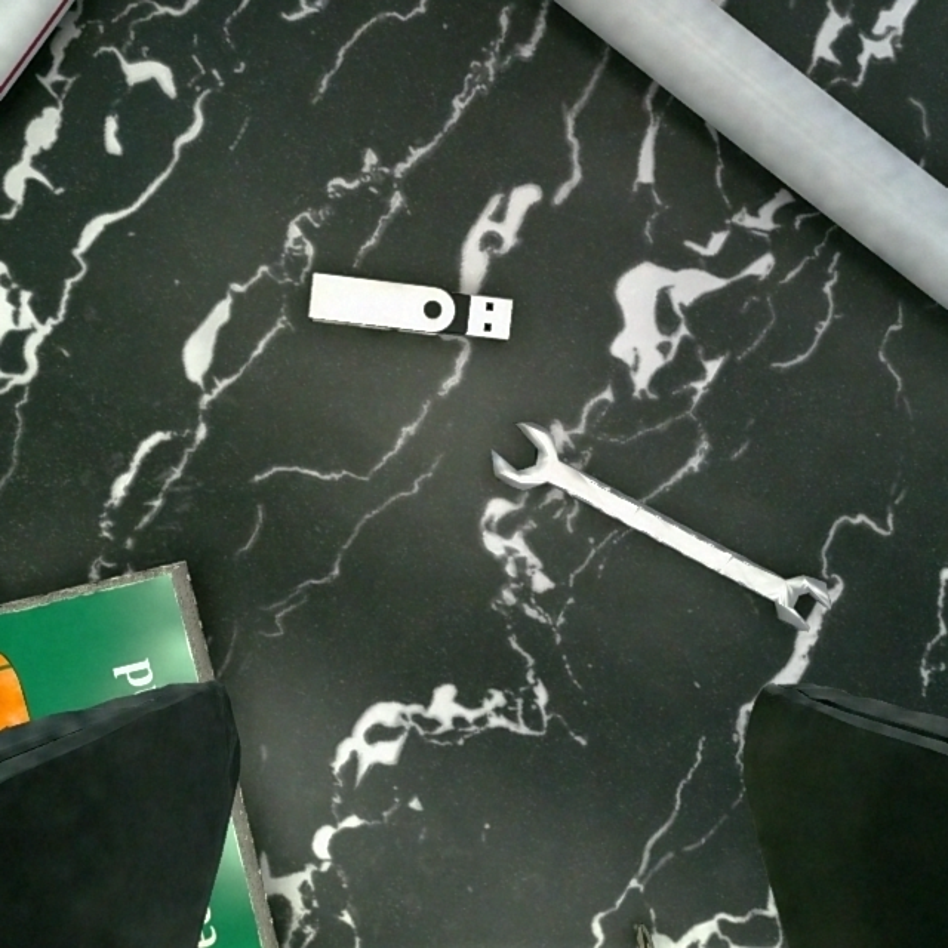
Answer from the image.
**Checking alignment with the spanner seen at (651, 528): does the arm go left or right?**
Right

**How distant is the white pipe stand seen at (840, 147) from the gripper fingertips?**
9.7 inches

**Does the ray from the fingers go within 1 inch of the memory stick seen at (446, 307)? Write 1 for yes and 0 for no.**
0

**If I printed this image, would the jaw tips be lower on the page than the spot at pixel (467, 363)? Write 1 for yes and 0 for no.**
1

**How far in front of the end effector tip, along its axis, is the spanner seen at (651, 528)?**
7.0 inches

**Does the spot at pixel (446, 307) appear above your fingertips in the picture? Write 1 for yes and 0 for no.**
1

